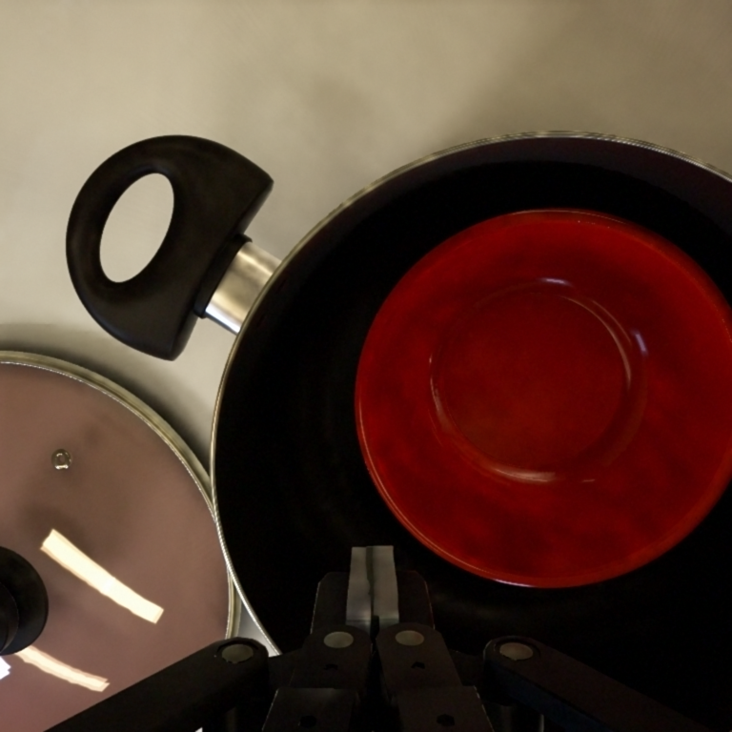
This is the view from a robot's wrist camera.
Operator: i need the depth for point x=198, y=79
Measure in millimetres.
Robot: 355 mm
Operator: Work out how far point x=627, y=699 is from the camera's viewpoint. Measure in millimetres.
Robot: 113 mm
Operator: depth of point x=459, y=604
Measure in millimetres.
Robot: 379 mm
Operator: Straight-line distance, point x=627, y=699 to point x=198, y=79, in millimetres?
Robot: 330 mm
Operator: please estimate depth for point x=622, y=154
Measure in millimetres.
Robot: 262 mm
